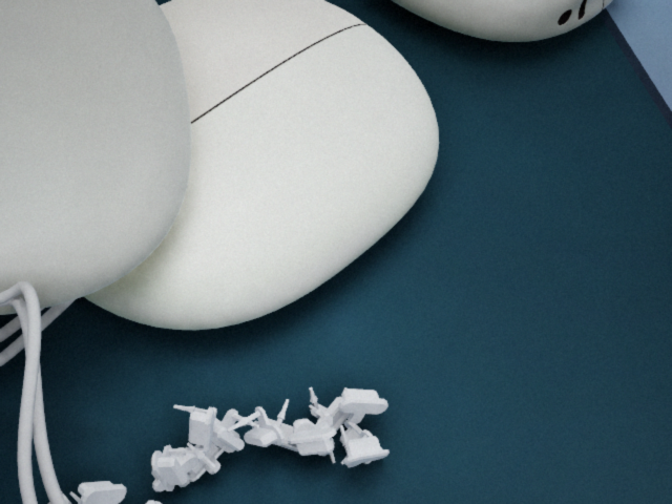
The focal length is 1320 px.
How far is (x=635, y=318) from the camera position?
1.029ft

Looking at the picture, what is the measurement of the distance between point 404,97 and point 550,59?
2.77 inches

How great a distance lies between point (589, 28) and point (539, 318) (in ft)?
0.350

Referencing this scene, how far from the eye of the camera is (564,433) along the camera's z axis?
291mm

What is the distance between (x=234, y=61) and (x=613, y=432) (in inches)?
4.76

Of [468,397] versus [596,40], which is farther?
[596,40]

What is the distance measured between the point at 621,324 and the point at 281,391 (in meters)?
0.083

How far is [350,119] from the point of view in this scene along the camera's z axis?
30.4cm

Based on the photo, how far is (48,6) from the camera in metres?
0.278

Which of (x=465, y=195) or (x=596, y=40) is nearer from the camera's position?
(x=465, y=195)

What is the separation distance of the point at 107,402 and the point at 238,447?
32mm

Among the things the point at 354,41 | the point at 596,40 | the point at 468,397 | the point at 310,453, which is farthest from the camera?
the point at 596,40

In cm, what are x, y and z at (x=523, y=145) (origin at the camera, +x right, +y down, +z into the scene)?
(4.9, -2.8, 34.5)

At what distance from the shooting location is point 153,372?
0.288 m

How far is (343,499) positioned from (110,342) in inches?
2.45

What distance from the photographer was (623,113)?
0.357 m

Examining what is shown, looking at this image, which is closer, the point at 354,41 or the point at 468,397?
the point at 468,397

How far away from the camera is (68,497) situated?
267 millimetres

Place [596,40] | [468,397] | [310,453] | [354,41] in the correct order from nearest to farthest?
[310,453]
[468,397]
[354,41]
[596,40]

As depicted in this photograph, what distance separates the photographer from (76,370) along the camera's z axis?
0.286 meters

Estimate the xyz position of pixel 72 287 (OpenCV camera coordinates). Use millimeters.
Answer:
(-49, 7, 247)

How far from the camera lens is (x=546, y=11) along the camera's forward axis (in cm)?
34.7

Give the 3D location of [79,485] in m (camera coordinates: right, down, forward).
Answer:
(-0.050, 0.045, 0.256)
